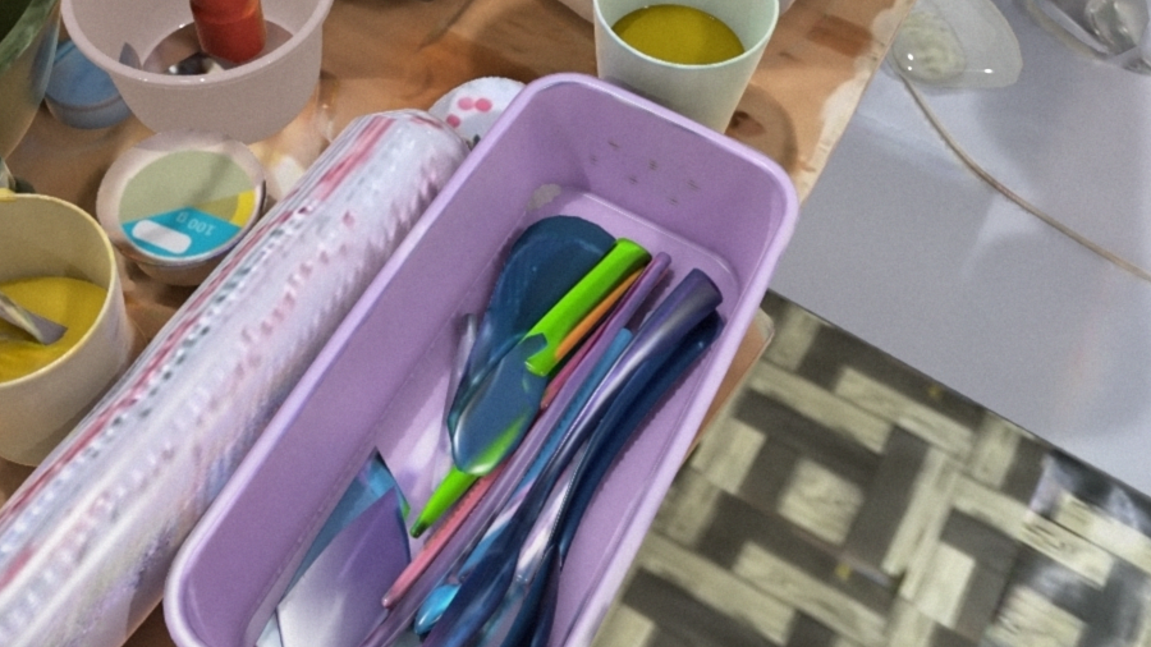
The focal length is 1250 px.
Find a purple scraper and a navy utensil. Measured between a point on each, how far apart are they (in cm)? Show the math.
Purple scraper: pixel (343, 587), depth ≈ 50.3 cm
Navy utensil: pixel (532, 634), depth ≈ 48.1 cm
Gap across the image ≈ 7.7 cm
Depth gap = 50.3 − 48.1 = 2.2 cm
Straight-line distance = √(gap across the image² + depth gap²) = √(7.7² + 2.2²) = 8.0 cm
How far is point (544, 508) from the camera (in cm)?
52.5
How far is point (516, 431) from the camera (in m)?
0.536
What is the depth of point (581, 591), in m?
0.508
